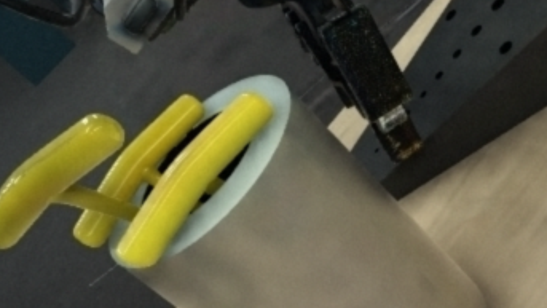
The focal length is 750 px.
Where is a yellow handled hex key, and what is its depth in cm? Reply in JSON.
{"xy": [230, 131], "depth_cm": 28.1}
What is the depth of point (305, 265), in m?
0.287
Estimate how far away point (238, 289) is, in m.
0.284
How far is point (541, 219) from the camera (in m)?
0.386
